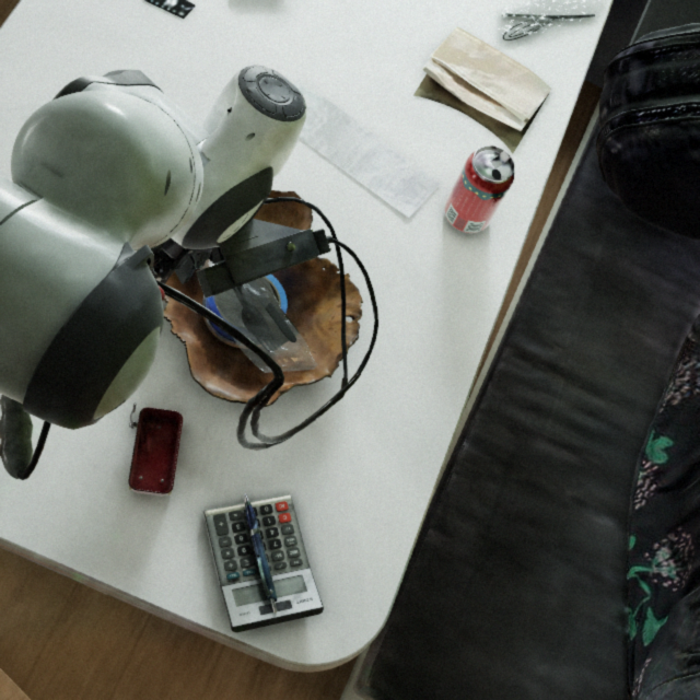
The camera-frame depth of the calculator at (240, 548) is 1.3 m.
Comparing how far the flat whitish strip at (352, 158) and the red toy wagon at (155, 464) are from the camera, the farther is the flat whitish strip.
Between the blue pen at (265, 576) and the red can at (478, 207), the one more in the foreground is the blue pen.
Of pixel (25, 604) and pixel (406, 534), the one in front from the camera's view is pixel (406, 534).
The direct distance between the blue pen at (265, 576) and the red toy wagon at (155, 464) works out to 0.2 m.
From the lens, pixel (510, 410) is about 1.7 m away.
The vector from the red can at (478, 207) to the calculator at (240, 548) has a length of 0.5 m.
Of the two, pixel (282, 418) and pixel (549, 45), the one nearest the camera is pixel (282, 418).
